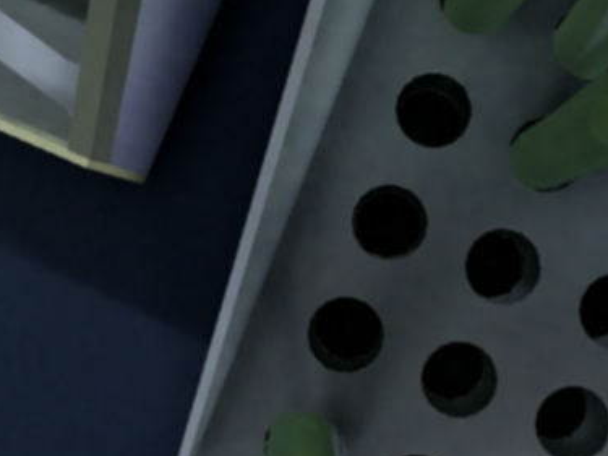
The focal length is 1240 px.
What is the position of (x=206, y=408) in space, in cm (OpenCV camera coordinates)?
(-1.3, 2.4, 16.6)

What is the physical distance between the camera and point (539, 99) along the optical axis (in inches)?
7.06

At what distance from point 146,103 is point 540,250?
2.50 inches

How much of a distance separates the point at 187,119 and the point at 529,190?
0.065 meters

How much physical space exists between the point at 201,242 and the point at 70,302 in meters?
0.025

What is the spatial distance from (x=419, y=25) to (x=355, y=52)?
0.033ft

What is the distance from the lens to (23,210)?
0.216 meters

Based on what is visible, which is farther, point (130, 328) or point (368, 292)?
point (130, 328)

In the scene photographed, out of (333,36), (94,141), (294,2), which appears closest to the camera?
(333,36)

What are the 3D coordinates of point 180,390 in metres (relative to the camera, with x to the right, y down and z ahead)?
(-0.021, 0.028, 0.214)

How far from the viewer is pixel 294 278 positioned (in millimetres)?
179

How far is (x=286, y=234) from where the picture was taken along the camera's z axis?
180 mm

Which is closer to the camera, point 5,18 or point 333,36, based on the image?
point 333,36

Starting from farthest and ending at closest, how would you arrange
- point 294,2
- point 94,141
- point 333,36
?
point 294,2 → point 94,141 → point 333,36

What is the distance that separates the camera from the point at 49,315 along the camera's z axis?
21.5 cm

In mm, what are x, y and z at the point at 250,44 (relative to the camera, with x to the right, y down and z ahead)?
(-9, -31, 214)

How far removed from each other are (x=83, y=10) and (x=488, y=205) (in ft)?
0.263

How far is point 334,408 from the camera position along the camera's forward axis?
0.178 m

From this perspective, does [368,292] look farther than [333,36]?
Yes

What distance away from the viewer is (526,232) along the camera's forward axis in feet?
0.585

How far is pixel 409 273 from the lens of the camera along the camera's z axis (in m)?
0.179

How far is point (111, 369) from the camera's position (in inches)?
8.44

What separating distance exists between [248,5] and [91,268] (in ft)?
0.173
